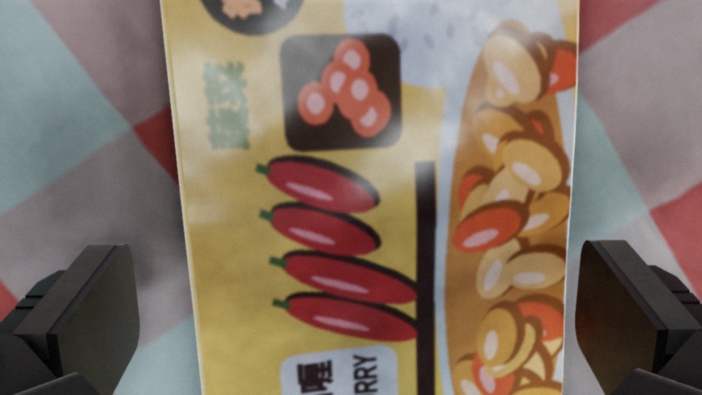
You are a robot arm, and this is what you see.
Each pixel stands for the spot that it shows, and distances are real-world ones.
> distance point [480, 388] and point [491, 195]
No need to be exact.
around 4 cm
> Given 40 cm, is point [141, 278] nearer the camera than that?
yes
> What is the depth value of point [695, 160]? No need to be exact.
around 17 cm
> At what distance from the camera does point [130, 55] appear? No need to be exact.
around 15 cm
